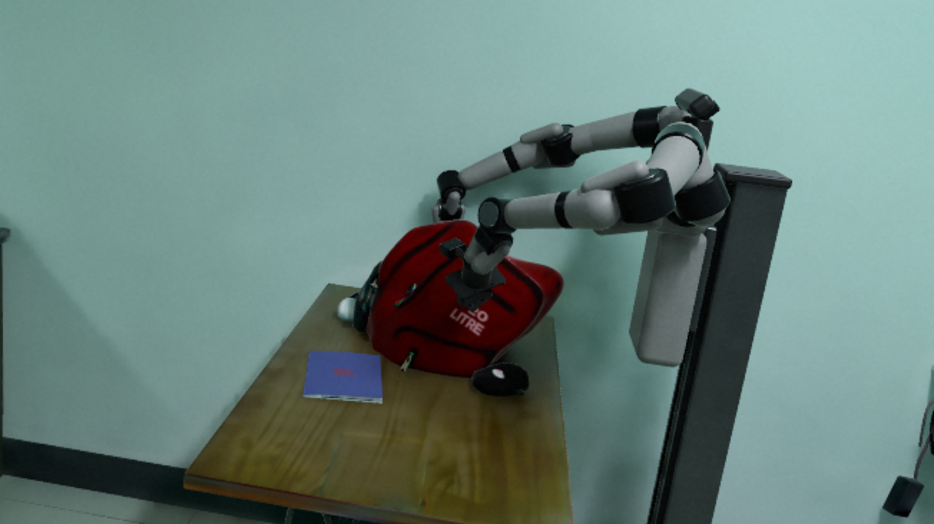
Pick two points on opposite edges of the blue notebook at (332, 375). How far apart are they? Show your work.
Physical size ≈ 14.8 cm
Opposite edges: (306, 373), (380, 379)
Size in the image = √((380 - 306)² + (379 - 373)²) = 74 px
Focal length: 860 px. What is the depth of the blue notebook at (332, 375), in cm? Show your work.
Depth = focal length · physical size / size in the image = 860 · 14.8 / 74 = 172.0 cm
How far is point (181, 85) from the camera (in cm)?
221.1
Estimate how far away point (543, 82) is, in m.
2.091
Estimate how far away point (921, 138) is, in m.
2.007
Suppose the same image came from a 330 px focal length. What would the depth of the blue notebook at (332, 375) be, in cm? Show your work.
Depth = focal length · physical size / size in the image = 330 · 14.8 / 74 = 66.0 cm
